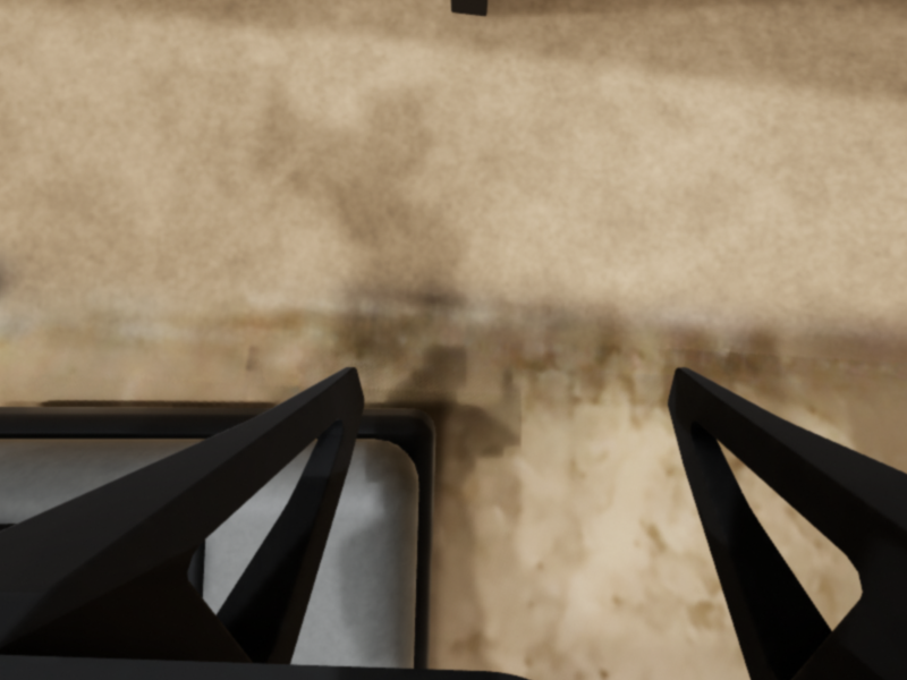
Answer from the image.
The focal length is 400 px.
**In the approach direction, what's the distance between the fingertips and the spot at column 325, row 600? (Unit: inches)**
Roughly 1.8 inches

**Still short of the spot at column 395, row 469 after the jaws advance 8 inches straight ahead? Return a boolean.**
False

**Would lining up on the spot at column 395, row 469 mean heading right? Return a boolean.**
False

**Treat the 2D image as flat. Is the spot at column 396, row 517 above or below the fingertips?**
Below

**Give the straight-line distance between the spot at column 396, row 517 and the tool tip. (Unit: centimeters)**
Roughly 24.0 centimeters

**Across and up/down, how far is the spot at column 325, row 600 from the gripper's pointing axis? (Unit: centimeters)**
12.6 centimeters left, 24.2 centimeters down

